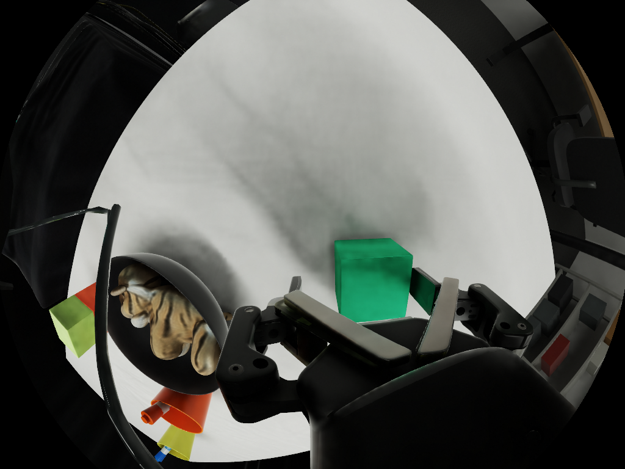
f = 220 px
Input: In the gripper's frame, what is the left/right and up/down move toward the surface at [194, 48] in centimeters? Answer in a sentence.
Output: Lining the jaws up with the surface at [194, 48] requires a translation of 16.3 cm left and 23.5 cm up.
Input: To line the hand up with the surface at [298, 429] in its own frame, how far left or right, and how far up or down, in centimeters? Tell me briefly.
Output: You'd move 5.9 cm left and 32.4 cm down.
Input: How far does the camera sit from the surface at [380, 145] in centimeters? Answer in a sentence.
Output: From the lens, the surface at [380, 145] is about 17.7 cm away.
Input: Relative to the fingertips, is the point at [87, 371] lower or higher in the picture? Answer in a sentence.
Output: The point at [87, 371] is lower in the picture.
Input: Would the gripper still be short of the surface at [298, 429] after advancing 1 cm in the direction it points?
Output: yep
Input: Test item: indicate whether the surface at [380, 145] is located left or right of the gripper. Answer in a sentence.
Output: In this image, the surface at [380, 145] sits on the gripper's right.
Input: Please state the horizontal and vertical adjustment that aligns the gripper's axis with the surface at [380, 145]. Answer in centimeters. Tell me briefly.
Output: Shift 2.6 cm right and 11.0 cm up.
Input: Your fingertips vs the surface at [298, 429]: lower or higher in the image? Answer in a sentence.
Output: The fingertips are higher in the image.
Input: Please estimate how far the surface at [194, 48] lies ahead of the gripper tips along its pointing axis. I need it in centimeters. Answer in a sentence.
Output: The forward distance from the fingertips along the tool axis to the surface at [194, 48] is 3.5 cm.
